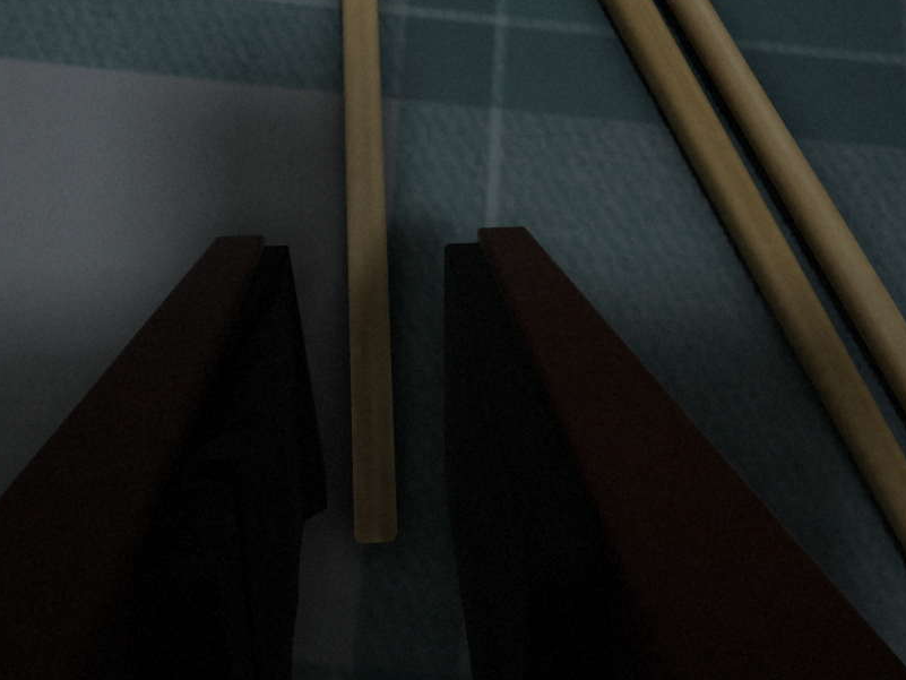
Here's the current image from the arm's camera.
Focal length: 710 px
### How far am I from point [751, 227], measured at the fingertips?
Distance is 6 centimetres.

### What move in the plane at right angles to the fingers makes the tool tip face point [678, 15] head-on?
Approximately 4 centimetres right and 3 centimetres up.

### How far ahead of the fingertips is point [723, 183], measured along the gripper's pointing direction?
Point [723, 183]: 3 centimetres.

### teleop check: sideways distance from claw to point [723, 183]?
Roughly 5 centimetres right for point [723, 183].

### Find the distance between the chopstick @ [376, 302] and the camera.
Estimated at 9 centimetres.

